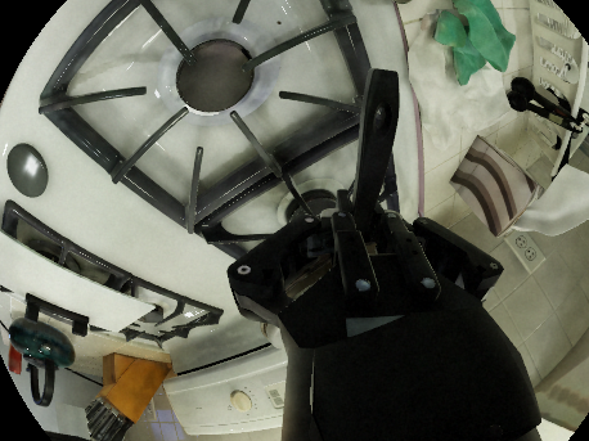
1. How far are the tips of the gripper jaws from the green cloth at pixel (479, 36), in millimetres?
About 207 mm.
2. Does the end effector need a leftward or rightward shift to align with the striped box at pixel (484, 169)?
Right.
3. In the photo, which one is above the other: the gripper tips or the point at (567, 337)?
The gripper tips.
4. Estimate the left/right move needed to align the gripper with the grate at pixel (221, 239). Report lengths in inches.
5.3 in to the left.
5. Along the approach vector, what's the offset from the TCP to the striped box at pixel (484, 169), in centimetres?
About 13.8 cm.
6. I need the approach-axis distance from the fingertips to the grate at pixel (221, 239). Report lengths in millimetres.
About 48 mm.
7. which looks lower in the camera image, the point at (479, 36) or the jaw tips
The jaw tips.
